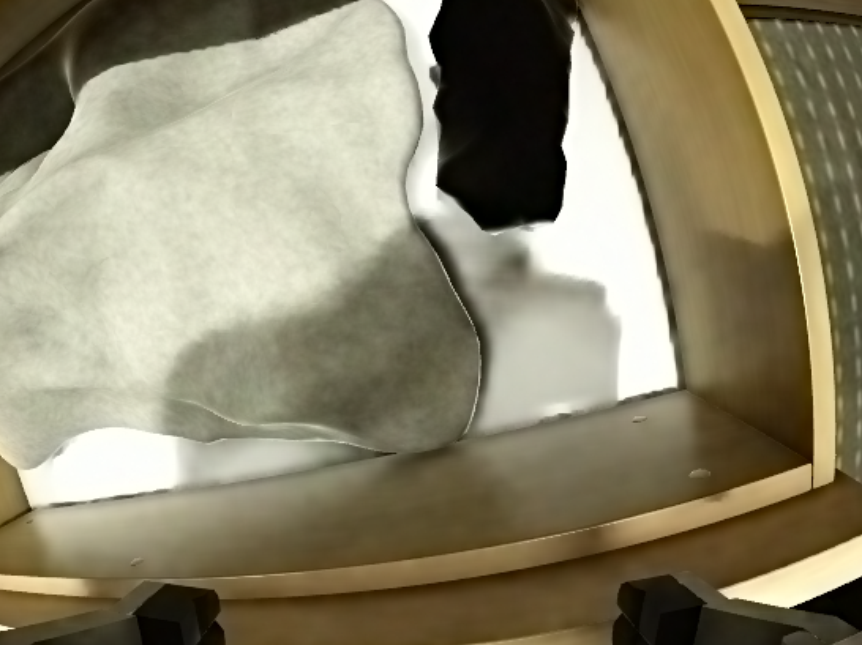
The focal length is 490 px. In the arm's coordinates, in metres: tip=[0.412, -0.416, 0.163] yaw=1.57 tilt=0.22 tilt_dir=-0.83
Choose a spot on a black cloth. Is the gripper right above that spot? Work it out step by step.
Black cloth: pixel (485, 123)
Where the gripper would land: (468, 401)
Error right in the picture: about 0.012 m
Error up in the picture: about 0.145 m
Picture right, in the arm's axes = (cos(yaw), sin(yaw)) = (cos(1.57), sin(1.57)) = (0.001, 1.000)
Picture up, in the arm's axes = (-sin(yaw), cos(yaw)) = (-1.000, 0.001)
Move = error right * picture right + error up * picture up = 0.012 * (0.001, 1.000) + 0.145 * (-1.000, 0.001) = (-0.145, 0.012) m
Goal = tip + move = (0.412, -0.416) + (-0.145, 0.012) = (0.267, -0.404) m
Distance to move = sqrt((-0.145)^2 + 0.012^2) = 0.145 m
Lined up (within 0.02 m)? 0.145 >= 0.02, so no
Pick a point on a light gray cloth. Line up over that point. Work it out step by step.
Light gray cloth: pixel (223, 295)
Where the gripper would land: (468, 401)
Error right in the picture: about -0.132 m
Error up in the picture: about 0.064 m
Picture right, in the arm's axes = (cos(yaw), sin(yaw)) = (cos(1.57), sin(1.57)) = (0.001, 1.000)
Picture up, in the arm's axes = (-sin(yaw), cos(yaw)) = (-1.000, 0.001)
Move = error right * picture right + error up * picture up = -0.132 * (0.001, 1.000) + 0.064 * (-1.000, 0.001) = (-0.064, -0.132) m
Goal = tip + move = (0.412, -0.416) + (-0.064, -0.132) = (0.348, -0.548) m
Distance to move = sqrt((-0.064)^2 + (-0.132)^2) = 0.147 m
Lined up to begin with (within 0.02 m)? 0.147 >= 0.02, so no
